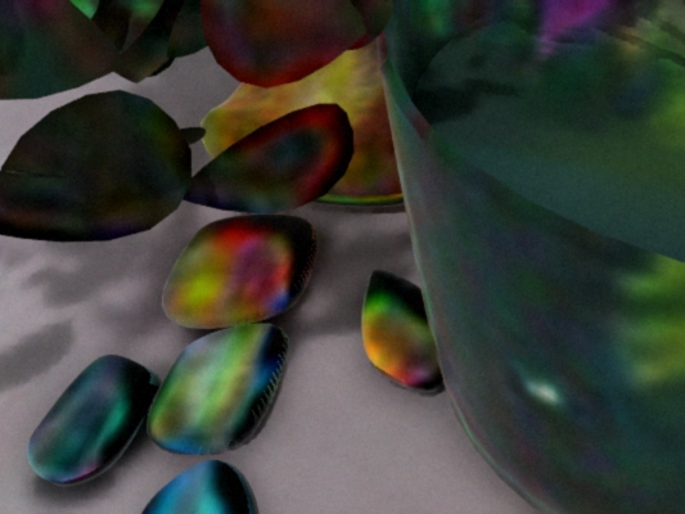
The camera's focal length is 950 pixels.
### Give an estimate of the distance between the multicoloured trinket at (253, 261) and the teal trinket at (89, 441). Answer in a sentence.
Taking depth into account, the multicoloured trinket at (253, 261) and the teal trinket at (89, 441) are 2.9 inches apart.

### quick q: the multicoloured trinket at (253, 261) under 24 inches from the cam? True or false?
True.

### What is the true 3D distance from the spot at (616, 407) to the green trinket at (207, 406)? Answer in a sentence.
The distance separating the spot at (616, 407) and the green trinket at (207, 406) is roughly 4.5 inches.

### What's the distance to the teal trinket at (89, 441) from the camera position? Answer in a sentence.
The distance between the lens and the teal trinket at (89, 441) is 9.8 inches.

